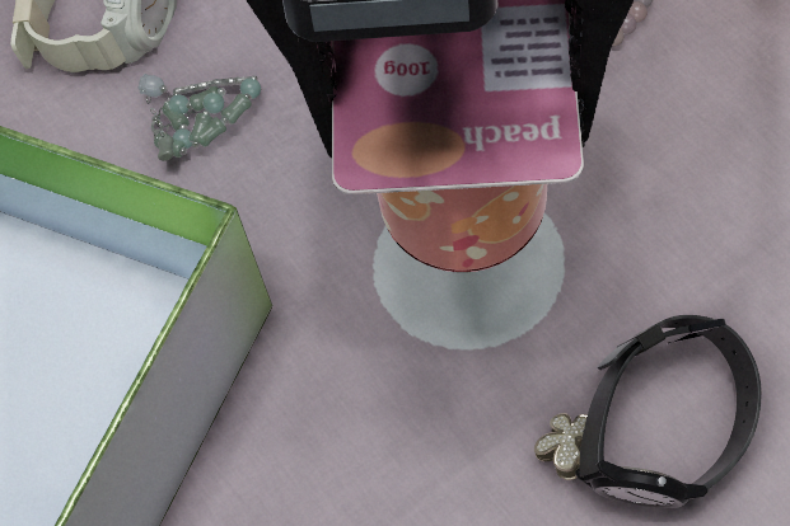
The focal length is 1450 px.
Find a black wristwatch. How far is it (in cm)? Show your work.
Pixel: (594, 466)
Endpoints: (653, 507), (694, 315)
Size in pixels = √((694 − 653)² + (507 − 315)²) = 196 px
Real size ≈ 6.7 cm
Distance = focal length × real size / size in pixels = 1450 × 6.7 / 196 = 49.6 cm
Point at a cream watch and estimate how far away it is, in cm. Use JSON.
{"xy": [131, 40], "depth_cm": 57.5}
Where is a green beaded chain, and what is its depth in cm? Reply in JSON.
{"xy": [214, 102], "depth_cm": 56.1}
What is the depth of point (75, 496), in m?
0.427
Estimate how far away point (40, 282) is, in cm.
54.0
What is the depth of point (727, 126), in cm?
56.6
